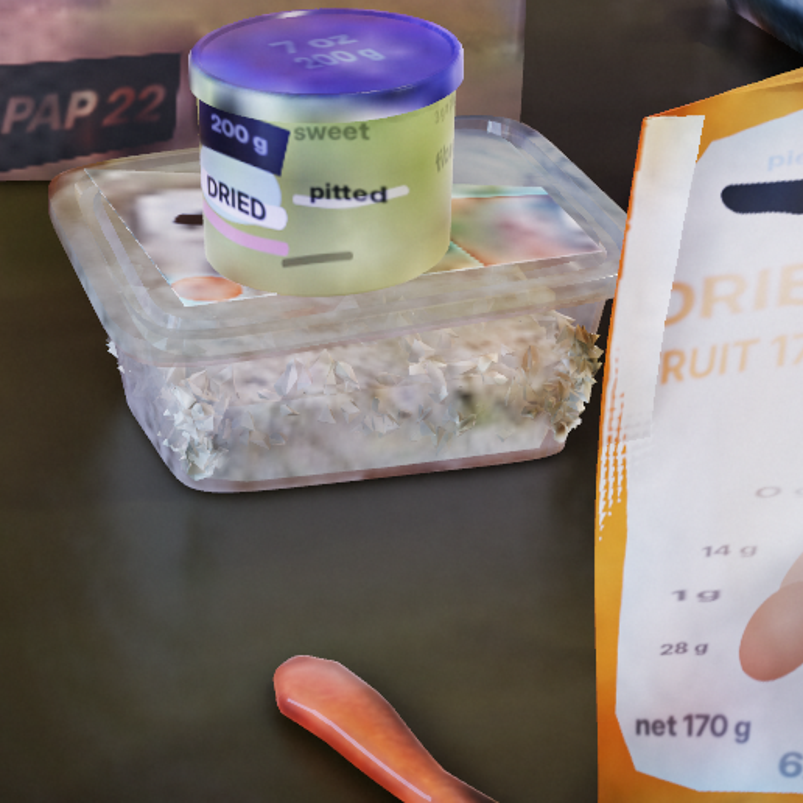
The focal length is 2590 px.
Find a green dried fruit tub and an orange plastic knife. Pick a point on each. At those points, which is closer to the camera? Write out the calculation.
Green dried fruit tub: at (343, 232), depth ≈ 77.2 cm
Orange plastic knife: at (380, 744), depth ≈ 65.1 cm
Comparison: 65.1 < 77.2
Closer to the camera: orange plastic knife
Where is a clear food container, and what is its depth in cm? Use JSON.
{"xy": [164, 271], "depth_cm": 79.0}
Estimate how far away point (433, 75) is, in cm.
77.5
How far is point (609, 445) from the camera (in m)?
0.579
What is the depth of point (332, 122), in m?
0.755
